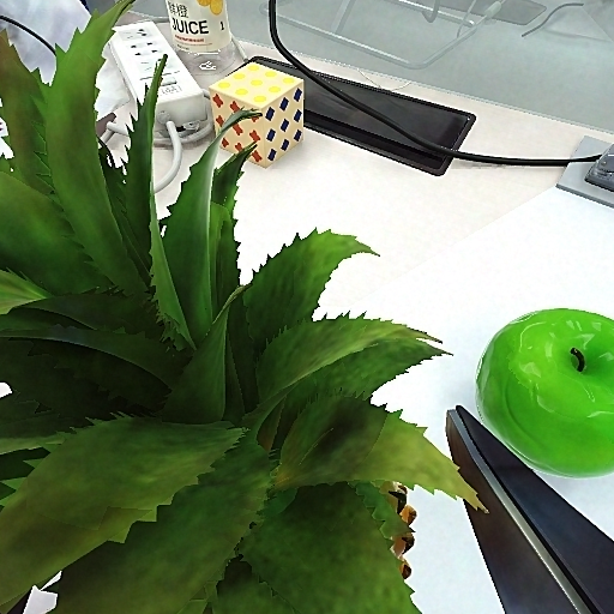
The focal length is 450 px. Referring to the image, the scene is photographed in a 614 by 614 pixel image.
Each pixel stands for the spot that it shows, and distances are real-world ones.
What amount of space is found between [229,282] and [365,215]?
0.298m

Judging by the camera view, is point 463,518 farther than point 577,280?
No

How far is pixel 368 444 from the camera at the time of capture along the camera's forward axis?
7.5 cm

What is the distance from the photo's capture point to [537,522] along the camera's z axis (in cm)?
7.6

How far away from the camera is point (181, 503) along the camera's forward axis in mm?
62

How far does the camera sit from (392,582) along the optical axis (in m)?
0.078

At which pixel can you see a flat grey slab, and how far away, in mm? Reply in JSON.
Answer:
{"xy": [570, 184], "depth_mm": 380}

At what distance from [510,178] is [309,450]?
1.231ft

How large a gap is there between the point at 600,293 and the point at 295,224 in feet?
0.730

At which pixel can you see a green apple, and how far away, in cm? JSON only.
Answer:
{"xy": [600, 419], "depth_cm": 18.6}

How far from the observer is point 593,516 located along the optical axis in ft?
0.749

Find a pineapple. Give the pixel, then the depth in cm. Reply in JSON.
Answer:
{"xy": [196, 407], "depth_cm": 6.8}

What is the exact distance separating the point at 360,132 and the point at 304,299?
1.268ft

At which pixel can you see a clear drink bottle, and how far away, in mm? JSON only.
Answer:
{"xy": [204, 8], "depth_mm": 440}

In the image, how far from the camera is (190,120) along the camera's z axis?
0.400m

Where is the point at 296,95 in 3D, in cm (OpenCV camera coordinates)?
(-0.9, -17.9, 37.8)

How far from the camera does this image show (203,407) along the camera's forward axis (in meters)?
0.070

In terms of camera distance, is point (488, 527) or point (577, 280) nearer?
point (488, 527)

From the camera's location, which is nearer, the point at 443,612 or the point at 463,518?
the point at 443,612

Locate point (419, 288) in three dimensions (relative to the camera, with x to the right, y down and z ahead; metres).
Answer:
(0.078, -0.013, 0.315)

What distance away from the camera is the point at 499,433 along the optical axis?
0.713 ft
